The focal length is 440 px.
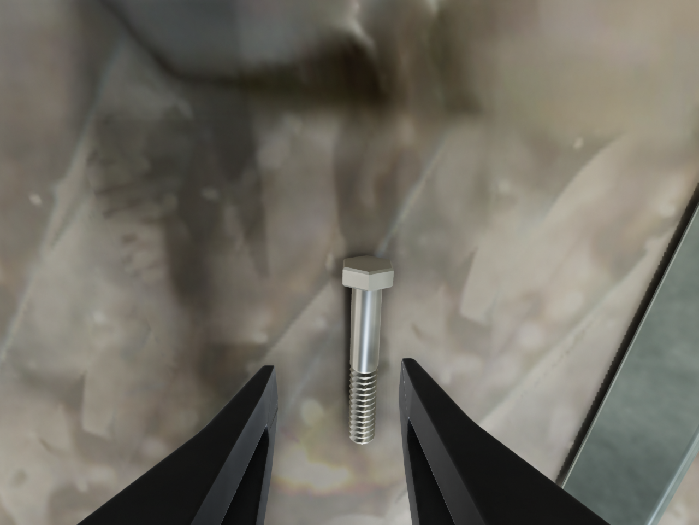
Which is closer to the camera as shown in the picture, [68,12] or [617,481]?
[68,12]

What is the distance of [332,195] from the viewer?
0.117m

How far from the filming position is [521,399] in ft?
0.435

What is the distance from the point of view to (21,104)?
0.110 meters

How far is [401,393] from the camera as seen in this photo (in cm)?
11.0

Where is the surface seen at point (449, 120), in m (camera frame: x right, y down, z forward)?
(0.026, -0.037, 0.113)

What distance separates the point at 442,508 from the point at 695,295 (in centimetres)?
8.8

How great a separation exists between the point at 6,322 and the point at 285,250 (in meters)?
0.082

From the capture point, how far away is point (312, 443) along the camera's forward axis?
0.443ft

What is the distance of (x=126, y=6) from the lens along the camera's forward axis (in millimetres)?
105

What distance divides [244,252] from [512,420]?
0.312ft

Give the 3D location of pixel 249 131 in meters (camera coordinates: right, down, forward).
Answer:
(-0.026, -0.034, 0.113)

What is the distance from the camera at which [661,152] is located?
11.6 centimetres

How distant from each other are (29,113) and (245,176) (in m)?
0.056

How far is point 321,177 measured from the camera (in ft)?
0.380

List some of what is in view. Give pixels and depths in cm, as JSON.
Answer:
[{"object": "silver metal hardware", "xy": [371, 271], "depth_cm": 10.7}]
